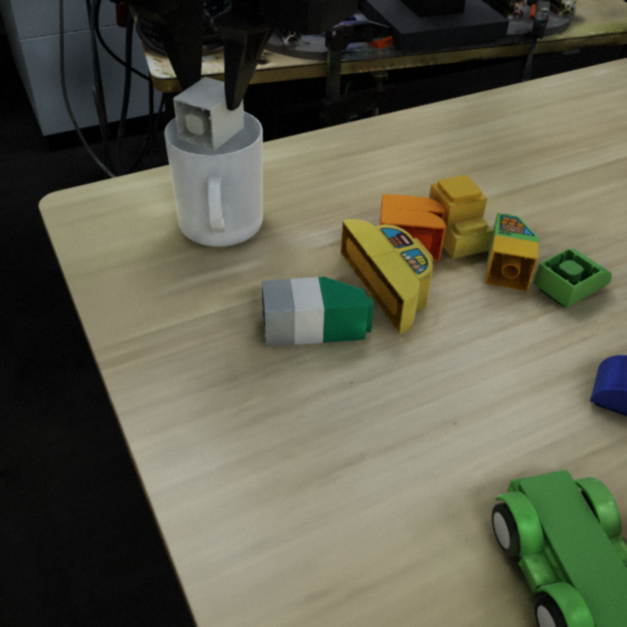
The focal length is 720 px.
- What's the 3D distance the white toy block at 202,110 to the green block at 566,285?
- About 28.1 cm.
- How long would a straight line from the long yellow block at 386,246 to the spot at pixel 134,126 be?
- About 195.9 cm.
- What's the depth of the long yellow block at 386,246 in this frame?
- About 51.1 cm.
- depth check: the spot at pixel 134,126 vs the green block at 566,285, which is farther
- The spot at pixel 134,126.
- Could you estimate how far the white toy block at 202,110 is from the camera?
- About 49.9 cm.
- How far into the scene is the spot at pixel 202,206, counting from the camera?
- About 52.9 cm.
